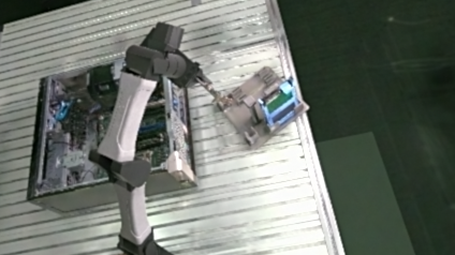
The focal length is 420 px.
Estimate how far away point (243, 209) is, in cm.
120.6
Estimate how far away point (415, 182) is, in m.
1.89
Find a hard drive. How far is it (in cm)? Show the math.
Pixel: (274, 113)
Endpoints: (265, 115), (296, 92)
Size in pixels = √((296 − 265)² + (115 − 92)²) = 39 px
Actual size ≈ 11.5 cm
Depth = focal length × actual size / size in pixels = 420 × 11.5 / 39 = 123.8 cm
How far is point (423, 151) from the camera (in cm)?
194.5
